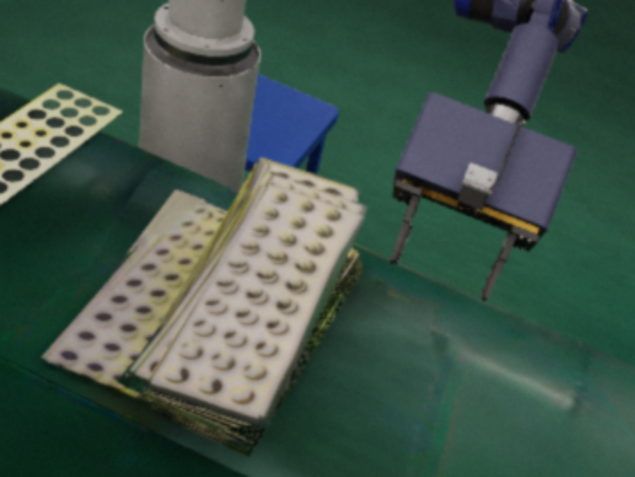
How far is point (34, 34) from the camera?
8.433 feet

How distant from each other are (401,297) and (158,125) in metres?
0.452

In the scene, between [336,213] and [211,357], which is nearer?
[211,357]

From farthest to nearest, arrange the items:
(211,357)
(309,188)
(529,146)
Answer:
1. (309,188)
2. (529,146)
3. (211,357)

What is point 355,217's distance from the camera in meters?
0.832

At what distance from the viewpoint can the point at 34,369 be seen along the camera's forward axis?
0.775 metres

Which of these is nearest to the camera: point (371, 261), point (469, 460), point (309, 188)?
point (469, 460)

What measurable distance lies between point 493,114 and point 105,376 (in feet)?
1.472

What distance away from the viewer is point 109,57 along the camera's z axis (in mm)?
2556

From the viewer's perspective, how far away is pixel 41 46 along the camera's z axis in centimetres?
252.7

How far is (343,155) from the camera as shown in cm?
241.0

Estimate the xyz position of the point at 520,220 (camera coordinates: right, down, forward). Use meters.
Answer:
(0.185, -0.016, 0.710)

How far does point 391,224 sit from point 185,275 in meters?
1.368

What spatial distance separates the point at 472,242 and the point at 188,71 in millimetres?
1297

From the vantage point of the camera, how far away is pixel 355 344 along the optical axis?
2.858ft

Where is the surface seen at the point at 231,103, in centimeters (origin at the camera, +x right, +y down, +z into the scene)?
(-11.9, -18.8, 112.8)

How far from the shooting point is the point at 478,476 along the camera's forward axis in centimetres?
77.1

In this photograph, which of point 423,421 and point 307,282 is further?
point 423,421

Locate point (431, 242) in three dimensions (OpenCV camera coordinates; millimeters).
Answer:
(320, 10, 2186)

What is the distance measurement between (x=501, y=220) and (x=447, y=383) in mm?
226

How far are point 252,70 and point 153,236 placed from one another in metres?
0.320

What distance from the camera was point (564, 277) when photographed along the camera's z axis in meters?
2.180

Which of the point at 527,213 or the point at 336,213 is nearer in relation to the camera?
the point at 527,213
